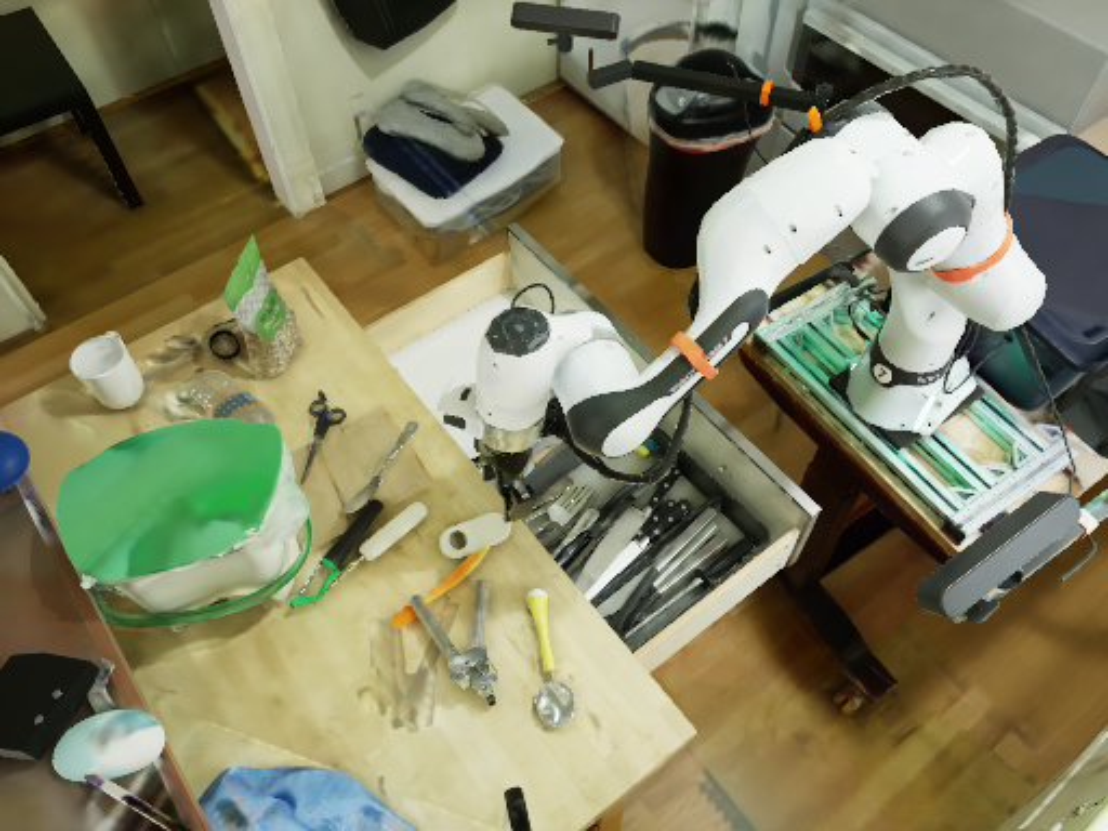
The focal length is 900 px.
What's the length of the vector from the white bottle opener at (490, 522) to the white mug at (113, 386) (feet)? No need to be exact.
2

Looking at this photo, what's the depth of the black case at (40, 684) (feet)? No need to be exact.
3

